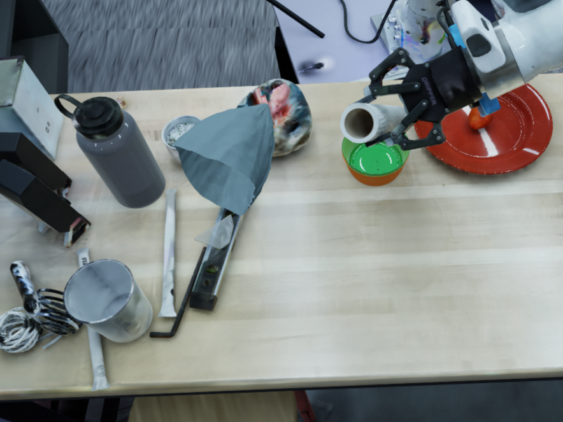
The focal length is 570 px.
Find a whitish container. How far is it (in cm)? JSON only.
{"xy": [114, 291], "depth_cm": 89.4}
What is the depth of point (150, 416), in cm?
112.2
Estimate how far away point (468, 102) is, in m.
0.738
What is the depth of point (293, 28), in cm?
150.1
